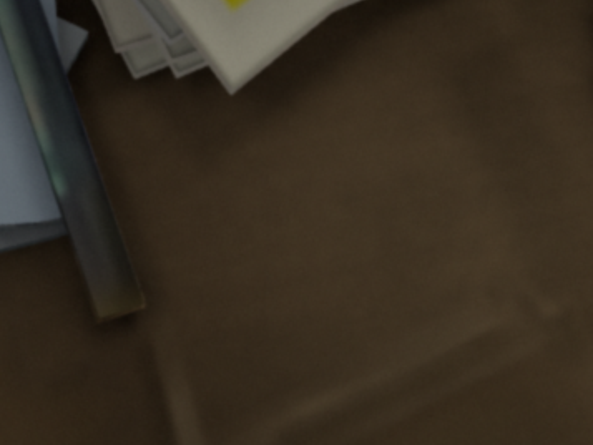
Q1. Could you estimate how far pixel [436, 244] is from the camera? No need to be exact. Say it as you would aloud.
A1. thirty-nine centimetres

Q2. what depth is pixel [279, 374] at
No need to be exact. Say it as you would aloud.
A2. thirty-seven centimetres

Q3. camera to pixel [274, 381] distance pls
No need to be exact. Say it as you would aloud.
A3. thirty-seven centimetres

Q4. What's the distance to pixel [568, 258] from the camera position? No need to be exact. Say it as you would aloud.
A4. forty centimetres

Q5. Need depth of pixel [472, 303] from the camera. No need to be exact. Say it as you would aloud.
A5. thirty-nine centimetres

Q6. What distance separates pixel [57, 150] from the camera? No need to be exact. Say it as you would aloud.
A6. thirty-five centimetres

